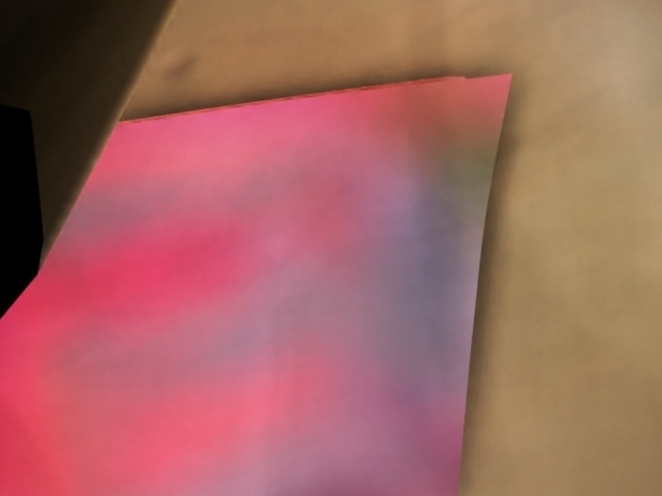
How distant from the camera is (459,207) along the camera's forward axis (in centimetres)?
12.3

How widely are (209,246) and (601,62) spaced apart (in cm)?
5.4

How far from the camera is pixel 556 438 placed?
0.141 m

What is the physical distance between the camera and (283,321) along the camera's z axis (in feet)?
0.425

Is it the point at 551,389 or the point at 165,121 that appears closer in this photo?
the point at 165,121

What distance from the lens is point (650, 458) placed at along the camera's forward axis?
142 mm

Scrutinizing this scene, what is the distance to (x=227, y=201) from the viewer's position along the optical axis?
4.90 inches

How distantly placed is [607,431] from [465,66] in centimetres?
5.3

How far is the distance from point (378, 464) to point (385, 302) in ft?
0.068

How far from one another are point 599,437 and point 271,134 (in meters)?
0.062

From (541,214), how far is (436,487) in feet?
0.122

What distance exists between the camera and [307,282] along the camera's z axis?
12.9 cm

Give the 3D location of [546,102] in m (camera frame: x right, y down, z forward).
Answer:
(0.027, -0.018, 0.132)

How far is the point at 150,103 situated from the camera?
0.129m

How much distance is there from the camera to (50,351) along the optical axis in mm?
126

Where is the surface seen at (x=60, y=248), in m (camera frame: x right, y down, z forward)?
(-0.032, 0.000, 0.123)

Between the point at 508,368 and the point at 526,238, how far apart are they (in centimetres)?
1.8

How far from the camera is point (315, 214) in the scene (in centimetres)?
12.6

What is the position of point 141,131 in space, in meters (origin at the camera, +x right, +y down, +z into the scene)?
(-0.022, -0.013, 0.118)
